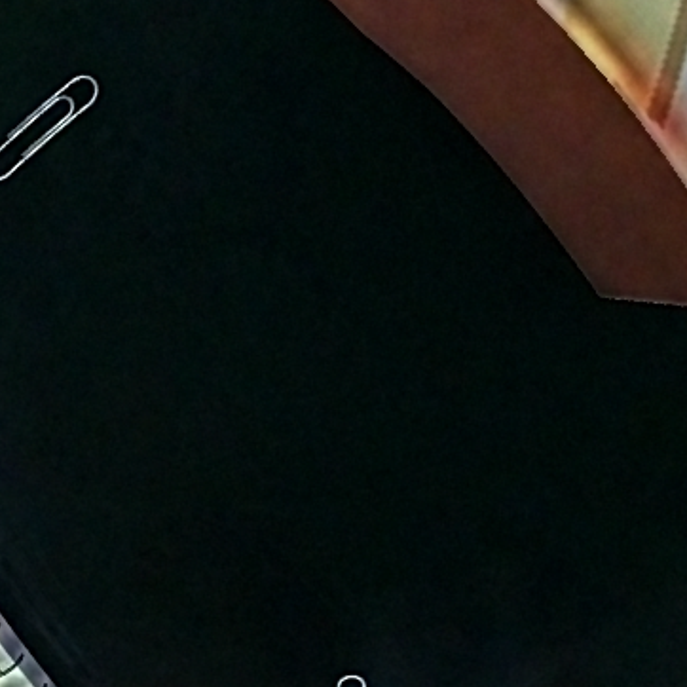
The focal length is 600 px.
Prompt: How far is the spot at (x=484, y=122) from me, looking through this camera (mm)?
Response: 96

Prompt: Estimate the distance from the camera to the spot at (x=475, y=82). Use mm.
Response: 87

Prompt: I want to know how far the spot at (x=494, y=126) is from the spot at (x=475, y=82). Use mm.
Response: 10

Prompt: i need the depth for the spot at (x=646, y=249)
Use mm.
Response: 80

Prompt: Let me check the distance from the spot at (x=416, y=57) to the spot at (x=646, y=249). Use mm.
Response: 50

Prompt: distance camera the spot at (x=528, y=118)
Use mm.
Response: 82

